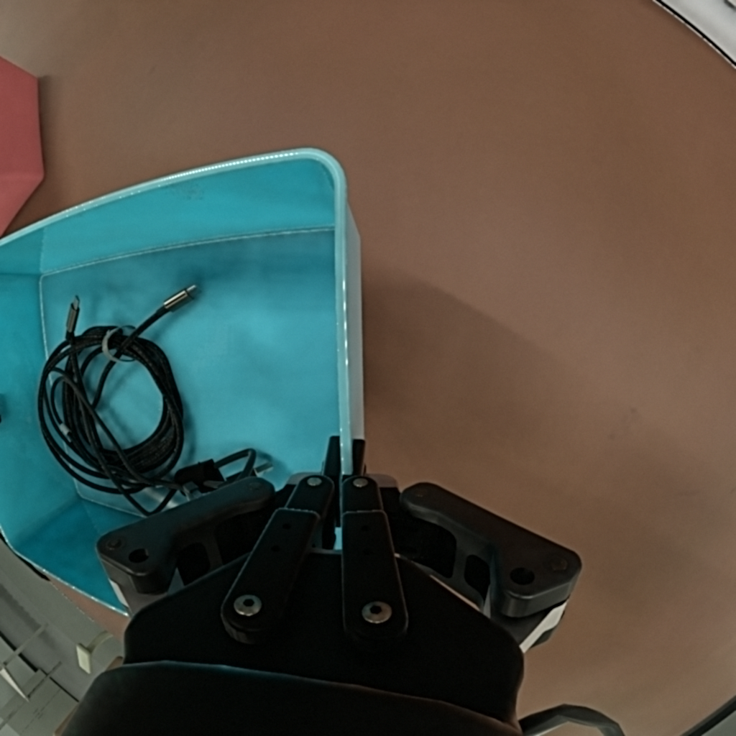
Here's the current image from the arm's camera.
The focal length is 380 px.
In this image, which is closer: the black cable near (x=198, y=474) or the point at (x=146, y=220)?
the point at (x=146, y=220)

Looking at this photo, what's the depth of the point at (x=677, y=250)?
around 0.229 metres

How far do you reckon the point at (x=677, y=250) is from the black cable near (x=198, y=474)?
around 0.406 metres

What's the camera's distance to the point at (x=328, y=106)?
around 0.252 metres

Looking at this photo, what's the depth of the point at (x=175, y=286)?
around 0.226 metres

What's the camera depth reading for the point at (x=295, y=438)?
around 0.234 metres

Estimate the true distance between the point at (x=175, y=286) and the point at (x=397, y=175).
around 0.176 metres

